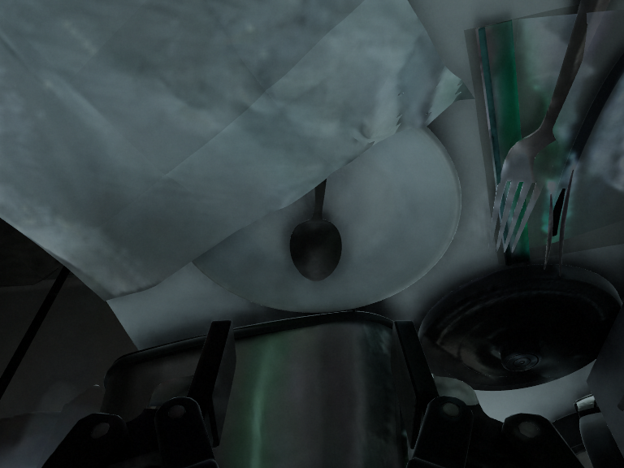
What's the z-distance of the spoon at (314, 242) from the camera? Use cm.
~30.2 centimeters.
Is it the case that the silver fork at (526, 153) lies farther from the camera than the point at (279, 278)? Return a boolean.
False
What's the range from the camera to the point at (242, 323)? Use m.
~0.371 meters.
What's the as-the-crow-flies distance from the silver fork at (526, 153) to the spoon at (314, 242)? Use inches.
~5.4 inches.
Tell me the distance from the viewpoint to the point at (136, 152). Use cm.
~23.2 centimeters.
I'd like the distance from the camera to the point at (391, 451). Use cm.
~26.8 centimeters.
